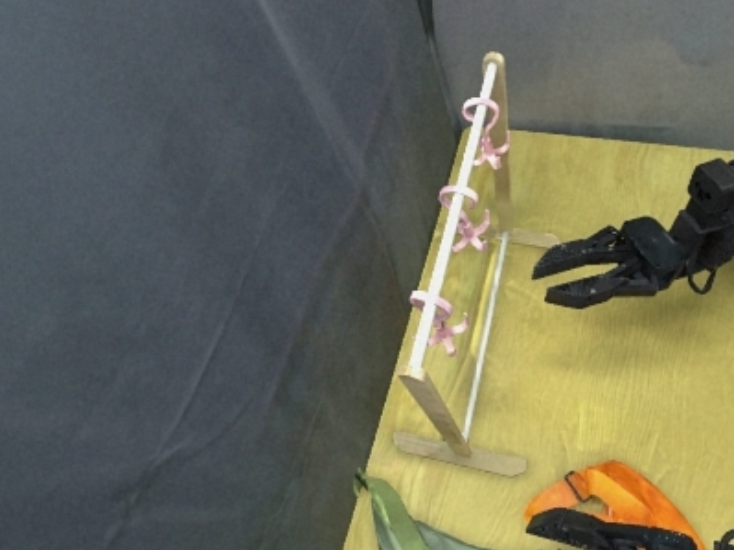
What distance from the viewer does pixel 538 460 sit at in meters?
0.888

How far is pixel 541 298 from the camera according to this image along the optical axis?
100.8 centimetres

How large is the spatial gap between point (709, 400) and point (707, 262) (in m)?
0.318

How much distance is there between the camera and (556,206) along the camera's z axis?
1087 millimetres

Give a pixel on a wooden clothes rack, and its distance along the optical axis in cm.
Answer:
(479, 460), 90.2 cm

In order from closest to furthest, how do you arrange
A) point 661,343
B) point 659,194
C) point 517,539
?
point 517,539 < point 661,343 < point 659,194

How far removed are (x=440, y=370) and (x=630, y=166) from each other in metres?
0.595

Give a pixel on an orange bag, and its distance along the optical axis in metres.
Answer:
(620, 497), 0.797 metres

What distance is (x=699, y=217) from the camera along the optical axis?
0.591 meters

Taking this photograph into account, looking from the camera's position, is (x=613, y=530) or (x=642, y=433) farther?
(x=642, y=433)

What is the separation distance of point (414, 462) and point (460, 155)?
679mm

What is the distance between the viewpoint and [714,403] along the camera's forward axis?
0.849m

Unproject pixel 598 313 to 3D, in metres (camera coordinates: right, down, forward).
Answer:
(0.445, 0.070, 0.966)

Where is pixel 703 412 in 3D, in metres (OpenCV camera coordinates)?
(0.565, 0.225, 0.848)

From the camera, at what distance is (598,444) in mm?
873

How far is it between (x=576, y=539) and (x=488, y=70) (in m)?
0.567

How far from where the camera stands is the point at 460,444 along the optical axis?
0.792 m

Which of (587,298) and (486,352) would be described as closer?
(587,298)

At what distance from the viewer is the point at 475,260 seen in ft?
3.555

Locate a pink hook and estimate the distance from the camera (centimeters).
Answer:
(440, 335), 62.5 centimeters
